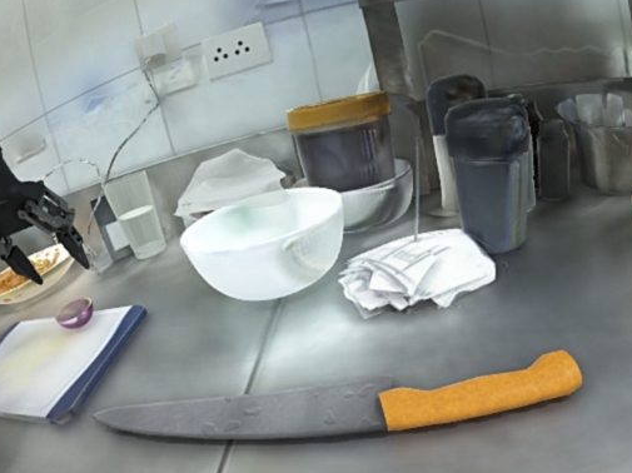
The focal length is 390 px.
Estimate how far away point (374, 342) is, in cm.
30.4
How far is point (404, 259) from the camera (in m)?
0.35
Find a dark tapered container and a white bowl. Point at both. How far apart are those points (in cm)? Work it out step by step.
Dark tapered container: at (493, 173), depth ≈ 34.9 cm
White bowl: at (220, 250), depth ≈ 34.3 cm
Gap in the image plane ≈ 26.7 cm
Depth gap = 34.9 − 34.3 = 0.6 cm
Distance = √(gap in the image plane² + depth gap²) = √(26.7² + 0.6²) = 26.7 cm
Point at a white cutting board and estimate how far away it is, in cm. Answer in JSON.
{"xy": [3, 384], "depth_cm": 31.3}
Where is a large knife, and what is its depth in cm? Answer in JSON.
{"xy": [352, 398], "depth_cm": 23.8}
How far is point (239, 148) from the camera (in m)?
0.64
